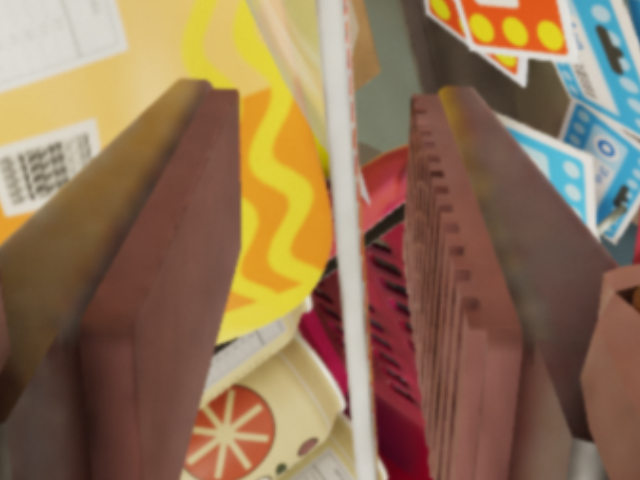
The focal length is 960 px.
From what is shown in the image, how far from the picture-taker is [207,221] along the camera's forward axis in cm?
8.3

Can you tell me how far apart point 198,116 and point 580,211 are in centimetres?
31.5

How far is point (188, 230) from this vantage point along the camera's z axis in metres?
0.072

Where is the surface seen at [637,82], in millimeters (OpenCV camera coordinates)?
(116, -58, 349)

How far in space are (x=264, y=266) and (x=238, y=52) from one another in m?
0.062

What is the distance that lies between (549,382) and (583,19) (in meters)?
0.331

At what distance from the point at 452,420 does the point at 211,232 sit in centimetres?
3.3

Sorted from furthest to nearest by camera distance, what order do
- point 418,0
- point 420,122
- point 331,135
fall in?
point 418,0
point 420,122
point 331,135

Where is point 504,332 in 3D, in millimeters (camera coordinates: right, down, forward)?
(10, 5, 54)

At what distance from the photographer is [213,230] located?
0.087m

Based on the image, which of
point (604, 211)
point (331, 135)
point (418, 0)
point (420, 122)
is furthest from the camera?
point (418, 0)

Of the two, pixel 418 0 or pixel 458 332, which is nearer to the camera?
pixel 458 332

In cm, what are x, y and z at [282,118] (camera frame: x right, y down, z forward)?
(-1.0, -3.3, 26.3)

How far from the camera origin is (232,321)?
284 mm

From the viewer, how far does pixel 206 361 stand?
0.084m

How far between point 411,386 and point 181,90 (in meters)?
0.448

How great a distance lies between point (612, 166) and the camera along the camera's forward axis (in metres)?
0.399

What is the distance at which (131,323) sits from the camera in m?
0.054

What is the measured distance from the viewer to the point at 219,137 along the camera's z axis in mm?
89

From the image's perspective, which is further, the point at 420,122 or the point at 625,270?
the point at 420,122

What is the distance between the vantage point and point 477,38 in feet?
1.139

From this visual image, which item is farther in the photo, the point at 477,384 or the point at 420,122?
the point at 420,122
